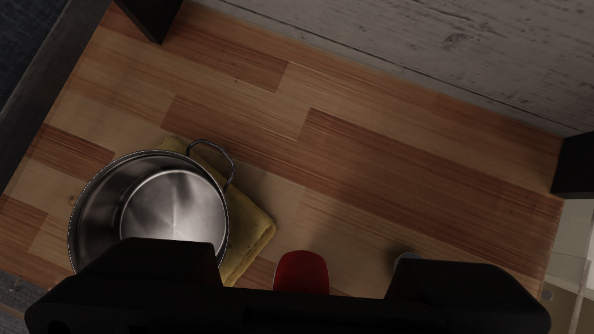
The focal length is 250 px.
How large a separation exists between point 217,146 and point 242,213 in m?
0.052

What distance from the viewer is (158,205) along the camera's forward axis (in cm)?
18.0

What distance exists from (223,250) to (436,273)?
13.1cm

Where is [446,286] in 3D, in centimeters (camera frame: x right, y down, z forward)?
(2.5, 2.0, 4.0)

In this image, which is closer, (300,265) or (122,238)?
(300,265)

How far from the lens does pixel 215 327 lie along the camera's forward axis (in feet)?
0.109

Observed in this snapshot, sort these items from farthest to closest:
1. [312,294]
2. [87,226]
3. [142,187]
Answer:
[142,187] → [87,226] → [312,294]

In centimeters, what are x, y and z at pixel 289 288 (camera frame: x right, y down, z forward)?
(-0.4, 6.3, 12.7)

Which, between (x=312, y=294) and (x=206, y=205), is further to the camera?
(x=206, y=205)

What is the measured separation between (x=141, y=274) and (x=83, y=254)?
16.1 centimetres

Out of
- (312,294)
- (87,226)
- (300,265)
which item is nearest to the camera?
(312,294)

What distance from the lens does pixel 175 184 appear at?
18.2 centimetres

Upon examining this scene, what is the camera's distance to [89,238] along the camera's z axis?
16.0 centimetres

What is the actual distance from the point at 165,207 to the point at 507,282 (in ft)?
0.630

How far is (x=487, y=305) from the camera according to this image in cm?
3.8

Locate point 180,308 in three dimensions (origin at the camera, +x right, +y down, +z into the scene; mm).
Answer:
(-16, 19, 33)

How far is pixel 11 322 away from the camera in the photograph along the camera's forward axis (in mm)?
679

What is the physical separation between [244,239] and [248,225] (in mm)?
10

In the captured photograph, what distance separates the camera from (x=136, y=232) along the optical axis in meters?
0.178

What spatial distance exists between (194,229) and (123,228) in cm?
5.2

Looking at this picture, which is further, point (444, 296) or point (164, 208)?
point (164, 208)

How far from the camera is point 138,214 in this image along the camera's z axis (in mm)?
180

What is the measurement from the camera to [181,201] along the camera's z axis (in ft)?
0.592
